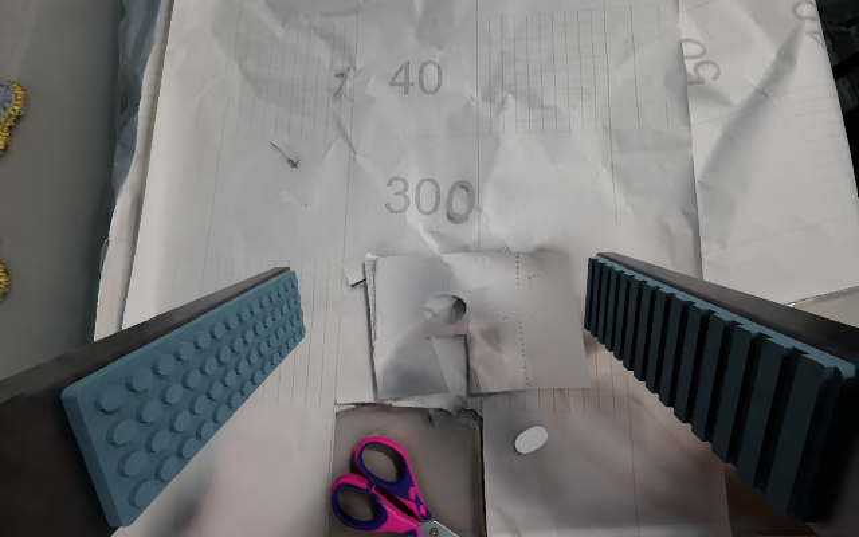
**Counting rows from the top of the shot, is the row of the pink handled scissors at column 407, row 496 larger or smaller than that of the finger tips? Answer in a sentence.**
The row number is larger for the pink handled scissors at column 407, row 496.

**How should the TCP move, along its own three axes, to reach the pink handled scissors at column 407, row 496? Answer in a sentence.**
Relative to the jaws and in their own frame, the pink handled scissors at column 407, row 496 are 2.0 cm left, 15.7 cm down and 5.4 cm forward.

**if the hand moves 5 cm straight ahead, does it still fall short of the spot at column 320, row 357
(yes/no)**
Yes

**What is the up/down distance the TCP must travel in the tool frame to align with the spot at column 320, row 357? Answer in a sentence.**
Looking through the wrist camera, the vertical separation between the gripper's forward line and the spot at column 320, row 357 is 8.3 cm down.

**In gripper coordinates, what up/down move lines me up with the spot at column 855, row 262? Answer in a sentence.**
The gripper's vertical error to the spot at column 855, row 262, expressed in its own frame, is 1.9 cm down.

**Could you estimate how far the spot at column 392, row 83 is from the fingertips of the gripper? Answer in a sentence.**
From the fingertips, the distance to the spot at column 392, row 83 comes to 21.9 cm.

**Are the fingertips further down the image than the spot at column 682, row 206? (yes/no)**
Yes.

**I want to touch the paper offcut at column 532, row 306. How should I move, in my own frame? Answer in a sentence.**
Measured from the fingertips in the gripper frame, the paper offcut at column 532, row 306 lies 6.5 cm right, 4.9 cm down and 10.9 cm forward.

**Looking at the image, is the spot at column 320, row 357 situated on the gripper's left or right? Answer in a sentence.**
Measured against the claw, the spot at column 320, row 357 lies left.

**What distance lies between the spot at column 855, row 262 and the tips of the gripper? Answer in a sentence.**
The spot at column 855, row 262 is located 32.8 cm from the end effector's fingertips.

